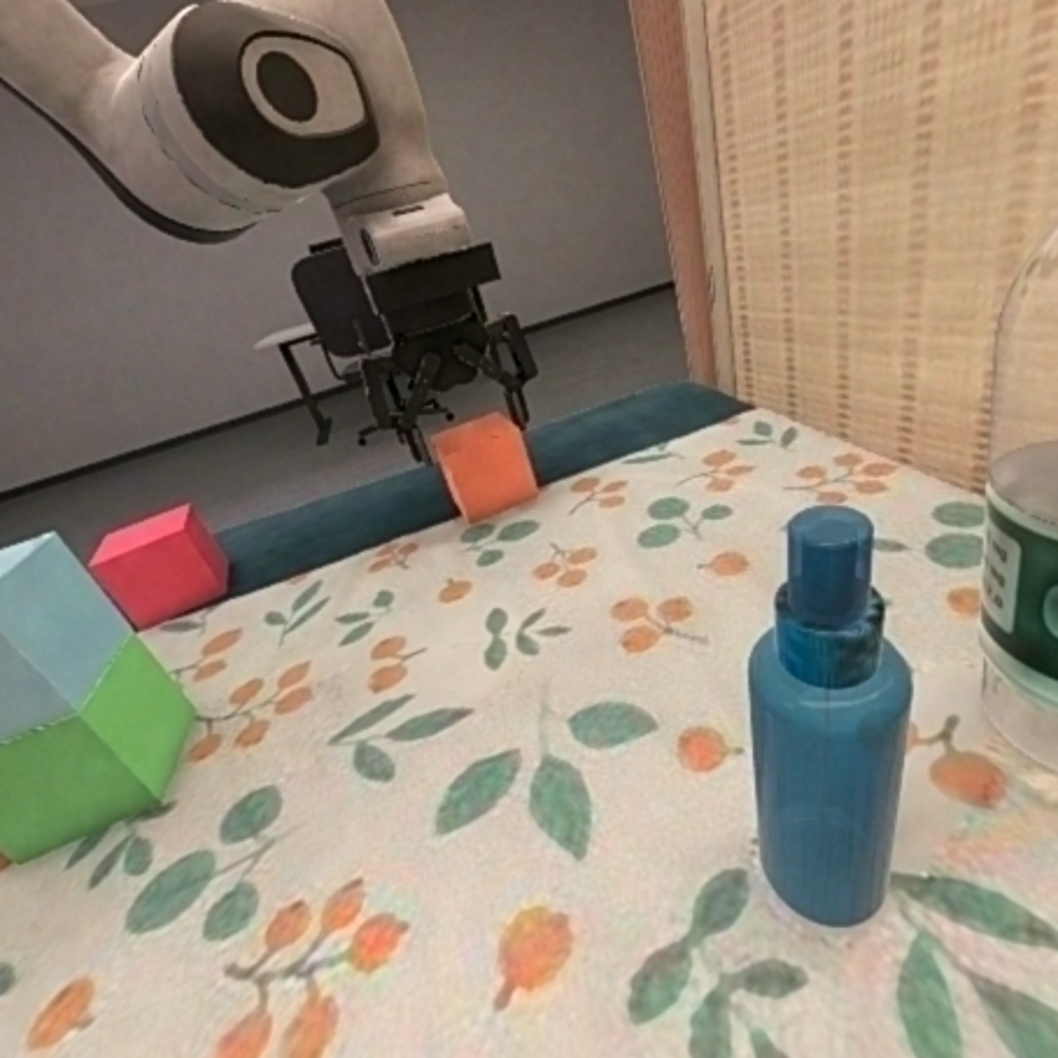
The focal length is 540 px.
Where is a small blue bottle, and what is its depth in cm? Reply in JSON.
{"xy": [842, 756], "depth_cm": 13.8}
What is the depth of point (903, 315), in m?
0.458
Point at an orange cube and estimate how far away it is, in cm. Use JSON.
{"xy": [481, 474], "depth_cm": 47.2}
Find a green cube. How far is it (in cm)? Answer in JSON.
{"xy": [24, 809], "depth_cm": 26.6}
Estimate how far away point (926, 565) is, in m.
0.307
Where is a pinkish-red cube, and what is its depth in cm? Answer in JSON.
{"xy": [168, 548], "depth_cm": 45.3}
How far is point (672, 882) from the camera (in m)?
0.198
